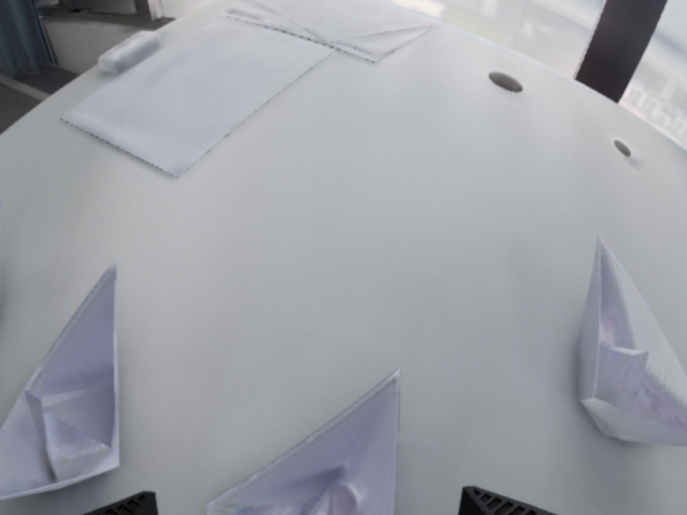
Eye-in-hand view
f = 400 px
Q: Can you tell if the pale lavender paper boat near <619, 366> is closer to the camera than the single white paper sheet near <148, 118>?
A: Yep.
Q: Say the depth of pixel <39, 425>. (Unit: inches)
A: I'd say 6.8 inches.
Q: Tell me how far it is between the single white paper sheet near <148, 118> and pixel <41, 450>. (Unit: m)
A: Straight line: 0.331 metres.
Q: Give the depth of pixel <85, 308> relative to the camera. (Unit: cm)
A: The camera is 18.5 centimetres from pixel <85, 308>.
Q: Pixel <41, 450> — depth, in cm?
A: Somewhere near 16.7 centimetres.
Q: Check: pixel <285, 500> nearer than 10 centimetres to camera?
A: Nope.
